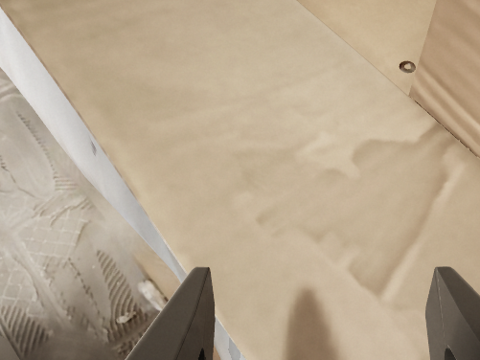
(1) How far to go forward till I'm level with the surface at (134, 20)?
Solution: 131 millimeters
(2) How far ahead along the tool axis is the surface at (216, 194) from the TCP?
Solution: 69 millimeters
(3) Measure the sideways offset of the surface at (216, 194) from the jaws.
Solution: 30 millimeters left
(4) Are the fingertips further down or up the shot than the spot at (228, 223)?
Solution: down
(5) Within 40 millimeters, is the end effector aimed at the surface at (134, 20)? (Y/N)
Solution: N
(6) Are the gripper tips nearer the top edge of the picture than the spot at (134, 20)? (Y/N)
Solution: N
